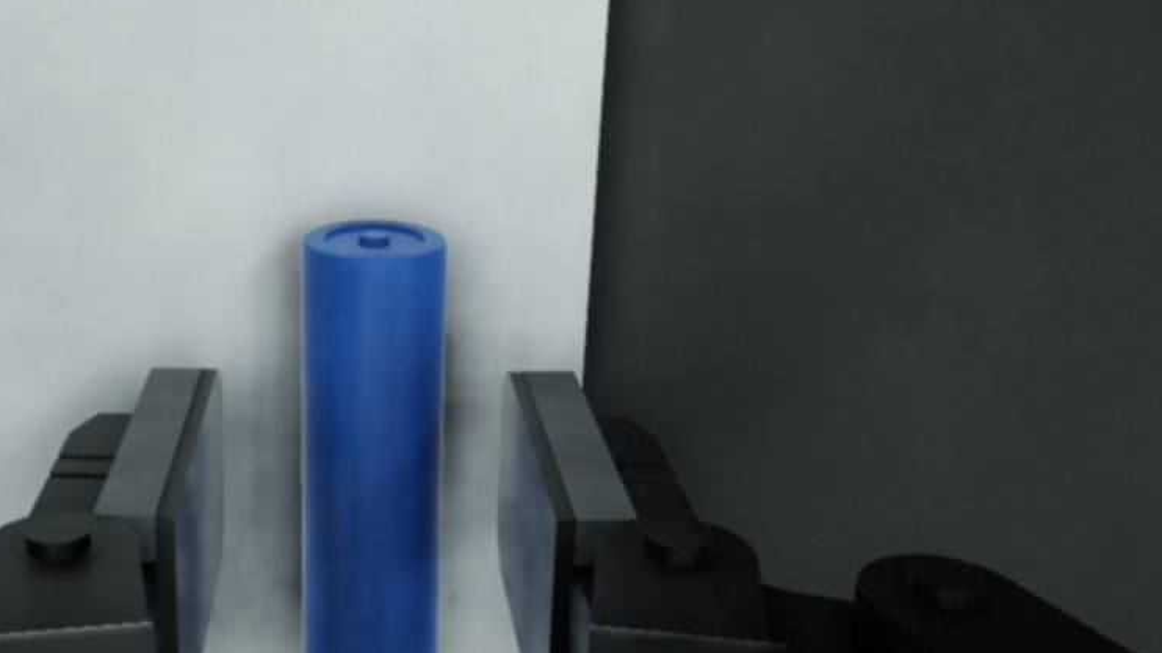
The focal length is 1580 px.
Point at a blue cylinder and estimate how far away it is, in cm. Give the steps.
Pixel: (354, 509)
Opposite edges: (302, 461), (441, 461)
Size in the image = 441 − 302 = 139 px
Physical size ≈ 1.4 cm
Depth = focal length × physical size ÷ size in the image = 1580 × 1.4 ÷ 139 = 15.9 cm
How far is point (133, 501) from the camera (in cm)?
12.9
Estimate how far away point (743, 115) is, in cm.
17.0
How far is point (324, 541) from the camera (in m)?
0.163
